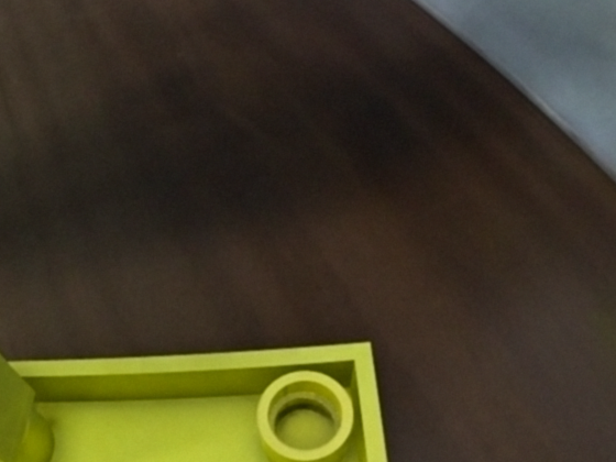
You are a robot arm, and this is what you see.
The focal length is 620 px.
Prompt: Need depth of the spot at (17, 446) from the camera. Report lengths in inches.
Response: 7.3 in

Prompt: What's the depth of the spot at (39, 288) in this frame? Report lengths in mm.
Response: 262 mm

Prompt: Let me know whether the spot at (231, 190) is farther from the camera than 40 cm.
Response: No

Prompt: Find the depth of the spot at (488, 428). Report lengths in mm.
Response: 224 mm

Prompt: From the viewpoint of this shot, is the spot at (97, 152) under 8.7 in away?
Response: No

